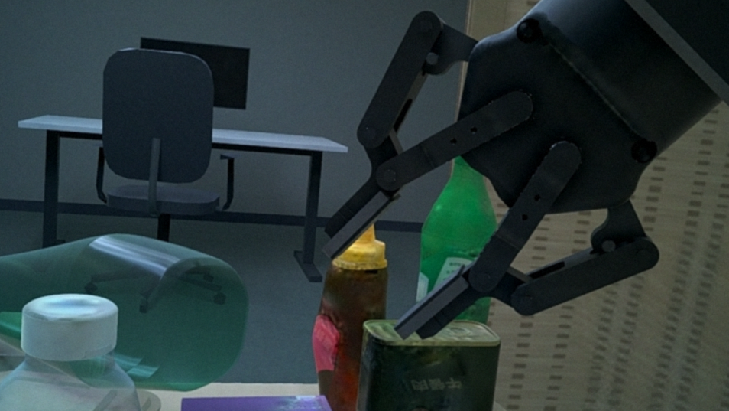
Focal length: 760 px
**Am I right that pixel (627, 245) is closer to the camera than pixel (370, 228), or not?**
Yes.

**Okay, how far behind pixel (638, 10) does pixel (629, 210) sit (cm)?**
5.8 cm.

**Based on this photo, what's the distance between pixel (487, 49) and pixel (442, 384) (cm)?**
30.1 cm.

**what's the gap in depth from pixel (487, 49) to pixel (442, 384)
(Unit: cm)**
23.6 cm.

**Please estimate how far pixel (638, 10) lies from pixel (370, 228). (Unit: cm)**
37.3 cm.

